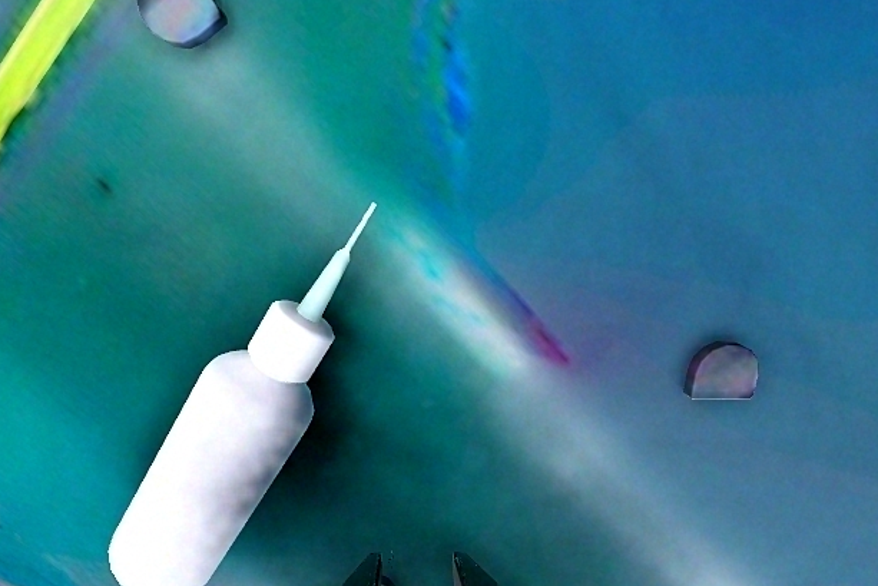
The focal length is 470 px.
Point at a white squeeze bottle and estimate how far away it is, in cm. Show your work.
Pixel: (265, 388)
Endpoints: (174, 424), (271, 481)
Span in pixels = √((271 - 174)² + (481 - 424)²) = 113 px
Real span ≈ 3.0 cm
Depth = focal length · real span / span in pixels = 470 · 3.0 / 113 = 12.5 cm
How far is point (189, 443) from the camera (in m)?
0.121
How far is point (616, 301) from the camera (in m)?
0.137
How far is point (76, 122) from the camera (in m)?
0.126
